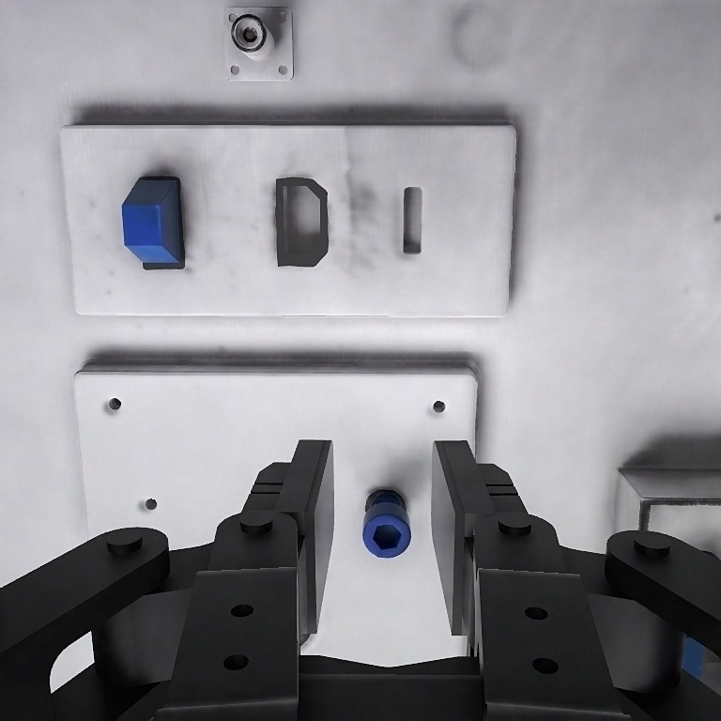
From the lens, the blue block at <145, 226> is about 18.1 cm away.
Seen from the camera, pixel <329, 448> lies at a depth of 14.8 cm.
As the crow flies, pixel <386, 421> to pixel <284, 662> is 13.6 cm.
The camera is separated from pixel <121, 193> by 19.5 cm.
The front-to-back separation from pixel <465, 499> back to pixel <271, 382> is 8.2 cm.
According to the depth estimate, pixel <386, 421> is 20.9 cm from the camera.
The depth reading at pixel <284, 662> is 7.4 cm.
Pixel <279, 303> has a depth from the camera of 20.1 cm.
